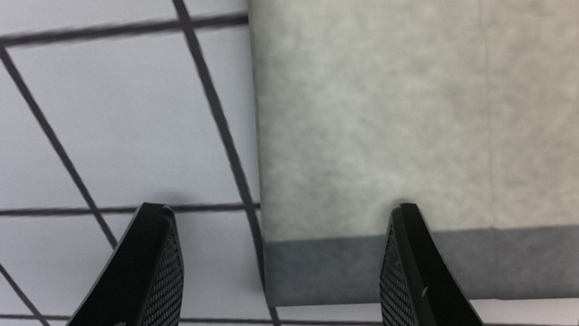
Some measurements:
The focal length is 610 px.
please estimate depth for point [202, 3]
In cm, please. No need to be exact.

Approx. 11 centimeters.

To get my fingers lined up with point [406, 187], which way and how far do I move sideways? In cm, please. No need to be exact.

Right: 3 centimeters.

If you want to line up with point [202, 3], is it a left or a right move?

Left.

